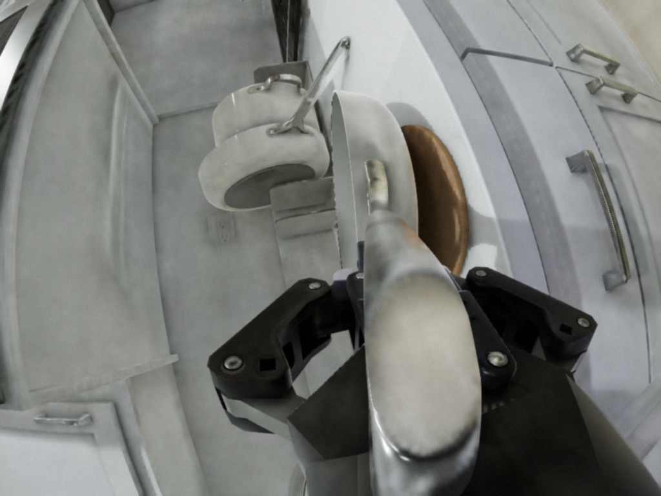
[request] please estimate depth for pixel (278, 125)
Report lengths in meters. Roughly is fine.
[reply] 0.57 m.
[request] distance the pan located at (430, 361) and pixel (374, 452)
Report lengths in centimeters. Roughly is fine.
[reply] 1 cm.
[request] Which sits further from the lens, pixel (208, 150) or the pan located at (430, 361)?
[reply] Pixel (208, 150).
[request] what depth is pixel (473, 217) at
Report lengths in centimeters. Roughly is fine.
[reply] 25 cm.
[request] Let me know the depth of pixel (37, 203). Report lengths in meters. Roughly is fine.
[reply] 0.32 m.
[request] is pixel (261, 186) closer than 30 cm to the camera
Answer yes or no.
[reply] No.
